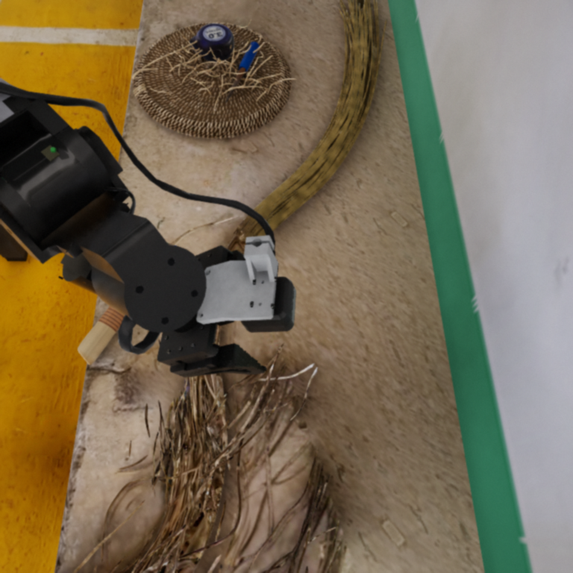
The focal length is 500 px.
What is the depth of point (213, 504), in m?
0.50
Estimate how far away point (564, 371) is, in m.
0.38
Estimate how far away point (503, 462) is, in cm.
47.2
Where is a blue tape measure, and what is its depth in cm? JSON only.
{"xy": [215, 33], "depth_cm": 75.6}
